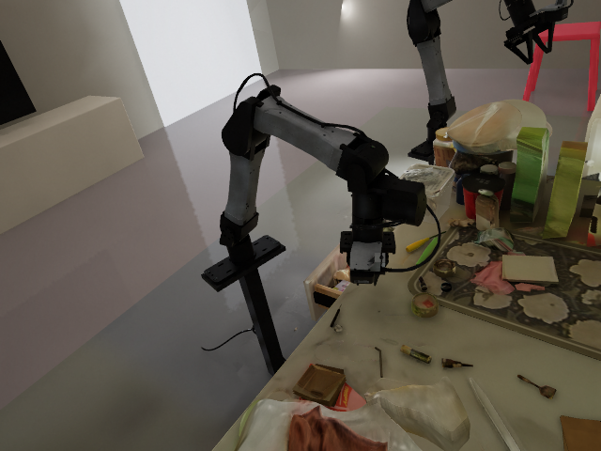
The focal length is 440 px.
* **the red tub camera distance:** 106 cm
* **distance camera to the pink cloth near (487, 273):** 92 cm
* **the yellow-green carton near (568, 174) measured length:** 21 cm
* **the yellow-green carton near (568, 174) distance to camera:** 90 cm
